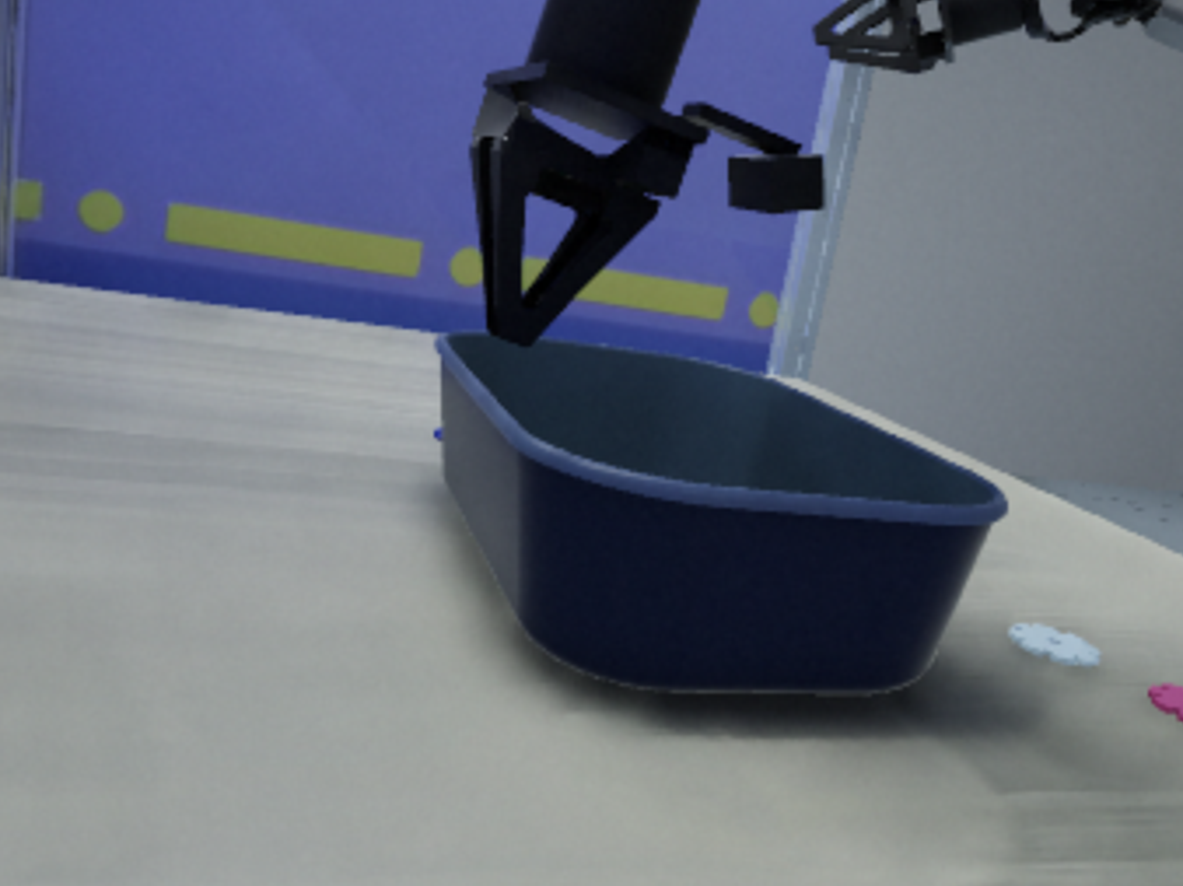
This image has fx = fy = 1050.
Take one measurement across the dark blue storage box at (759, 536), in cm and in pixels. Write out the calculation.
True size ≈ 19.0 cm
Opposite edges: (452, 492), (976, 567)
Apparent size = √((976 - 452)² + (567 - 492)²) = 529 px
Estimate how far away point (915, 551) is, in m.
0.31
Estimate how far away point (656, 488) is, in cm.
28.1
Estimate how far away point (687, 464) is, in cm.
53.1
